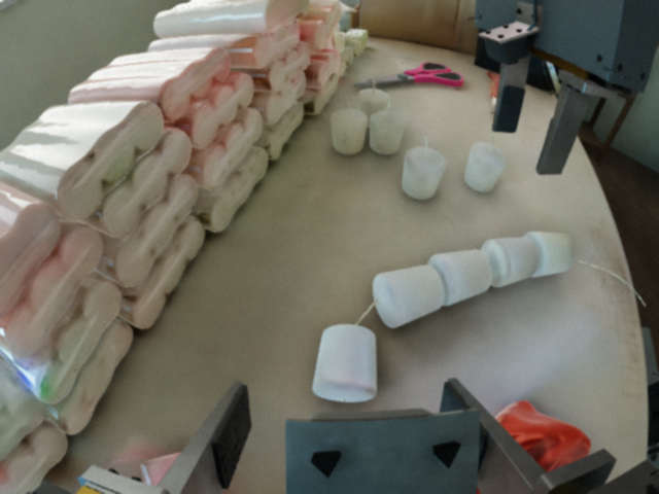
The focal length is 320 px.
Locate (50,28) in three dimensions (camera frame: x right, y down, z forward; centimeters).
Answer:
(-127.7, -100.3, 79.3)

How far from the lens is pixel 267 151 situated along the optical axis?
0.307m

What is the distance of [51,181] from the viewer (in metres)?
0.130

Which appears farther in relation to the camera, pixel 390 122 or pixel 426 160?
pixel 390 122

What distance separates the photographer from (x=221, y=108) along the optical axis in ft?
0.802

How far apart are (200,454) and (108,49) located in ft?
6.373

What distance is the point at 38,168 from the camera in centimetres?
13.7

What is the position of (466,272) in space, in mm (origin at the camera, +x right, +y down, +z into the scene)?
(93, 17, 201)

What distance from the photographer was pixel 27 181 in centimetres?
13.8

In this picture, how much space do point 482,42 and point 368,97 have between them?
38.2 centimetres

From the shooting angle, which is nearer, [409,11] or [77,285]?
[77,285]

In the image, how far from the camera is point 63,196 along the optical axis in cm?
13.2

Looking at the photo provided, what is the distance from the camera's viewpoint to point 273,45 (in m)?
0.262

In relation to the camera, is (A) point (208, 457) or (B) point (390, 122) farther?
(B) point (390, 122)

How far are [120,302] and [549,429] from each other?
27.8cm

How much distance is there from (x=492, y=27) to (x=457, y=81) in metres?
0.279

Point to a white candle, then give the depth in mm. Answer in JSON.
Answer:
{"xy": [339, 369], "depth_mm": 164}

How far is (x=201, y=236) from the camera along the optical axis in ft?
0.833
